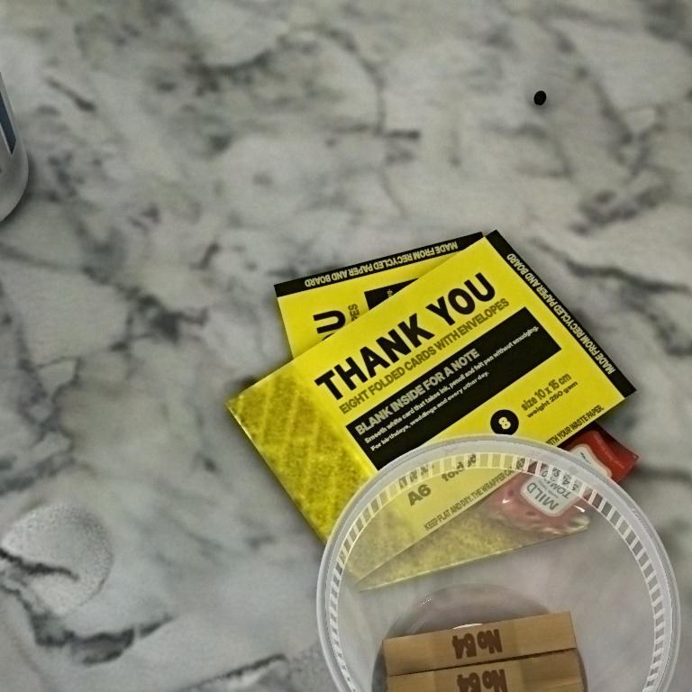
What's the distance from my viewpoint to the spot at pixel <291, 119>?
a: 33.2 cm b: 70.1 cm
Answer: b
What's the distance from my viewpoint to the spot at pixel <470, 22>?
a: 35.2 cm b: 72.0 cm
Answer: b
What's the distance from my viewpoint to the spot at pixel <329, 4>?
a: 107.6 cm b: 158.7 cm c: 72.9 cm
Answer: c
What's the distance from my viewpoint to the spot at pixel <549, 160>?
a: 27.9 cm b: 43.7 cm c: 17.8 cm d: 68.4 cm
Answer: d
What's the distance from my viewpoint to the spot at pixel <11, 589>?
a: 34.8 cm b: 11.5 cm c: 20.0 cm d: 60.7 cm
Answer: d
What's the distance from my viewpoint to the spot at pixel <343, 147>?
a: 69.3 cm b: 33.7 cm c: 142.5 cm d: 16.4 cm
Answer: a
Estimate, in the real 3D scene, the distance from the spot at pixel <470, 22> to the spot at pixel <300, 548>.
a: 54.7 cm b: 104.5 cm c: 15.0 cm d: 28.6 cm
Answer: d
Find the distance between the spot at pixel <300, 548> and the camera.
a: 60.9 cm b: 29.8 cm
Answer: a
